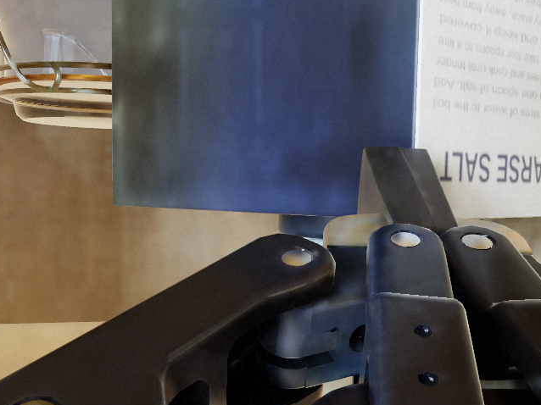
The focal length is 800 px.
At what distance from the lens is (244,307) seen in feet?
0.353

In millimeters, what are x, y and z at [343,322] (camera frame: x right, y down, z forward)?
(11, 18, 121)

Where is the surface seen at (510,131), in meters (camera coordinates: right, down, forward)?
(0.058, -0.017, 0.196)

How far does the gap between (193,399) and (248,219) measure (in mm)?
293

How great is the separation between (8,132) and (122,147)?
11.6 cm

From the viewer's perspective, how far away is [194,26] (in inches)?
9.33

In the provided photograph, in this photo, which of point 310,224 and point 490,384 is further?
point 310,224

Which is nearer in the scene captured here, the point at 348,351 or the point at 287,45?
the point at 348,351

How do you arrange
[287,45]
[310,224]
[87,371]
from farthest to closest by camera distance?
[310,224], [287,45], [87,371]

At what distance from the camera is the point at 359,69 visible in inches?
7.34

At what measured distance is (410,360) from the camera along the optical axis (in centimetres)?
9.2

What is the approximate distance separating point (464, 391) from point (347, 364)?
40mm

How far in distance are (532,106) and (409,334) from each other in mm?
122

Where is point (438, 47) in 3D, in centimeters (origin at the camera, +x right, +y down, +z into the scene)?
(3.7, -3.4, 17.7)

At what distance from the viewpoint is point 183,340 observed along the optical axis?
100 millimetres

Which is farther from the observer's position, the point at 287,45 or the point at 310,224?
the point at 310,224

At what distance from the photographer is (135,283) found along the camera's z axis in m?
0.384

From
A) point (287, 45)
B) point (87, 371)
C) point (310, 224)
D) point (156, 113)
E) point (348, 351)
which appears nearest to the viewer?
point (87, 371)

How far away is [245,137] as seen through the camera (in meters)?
0.219

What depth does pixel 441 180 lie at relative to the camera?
0.180 metres

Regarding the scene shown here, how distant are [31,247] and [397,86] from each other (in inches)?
9.44

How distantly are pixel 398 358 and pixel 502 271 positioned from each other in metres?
0.034

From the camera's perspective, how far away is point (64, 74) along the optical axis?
11.19 inches
